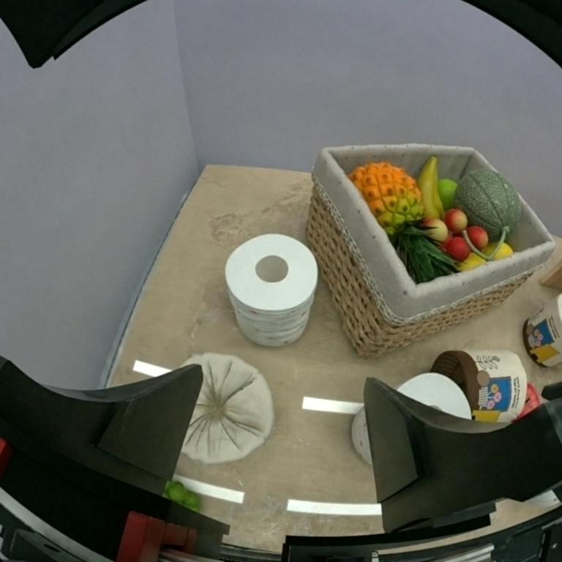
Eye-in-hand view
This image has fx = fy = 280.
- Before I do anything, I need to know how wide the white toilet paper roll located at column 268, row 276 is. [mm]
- Looks like 97 mm.
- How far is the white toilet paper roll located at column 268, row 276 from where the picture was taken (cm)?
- Its depth is about 38 cm.
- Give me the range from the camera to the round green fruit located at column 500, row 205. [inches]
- Somewhere near 12 in.
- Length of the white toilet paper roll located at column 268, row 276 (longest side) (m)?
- Estimated 0.15 m.
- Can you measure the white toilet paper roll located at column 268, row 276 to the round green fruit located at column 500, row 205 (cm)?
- The distance is about 36 cm.
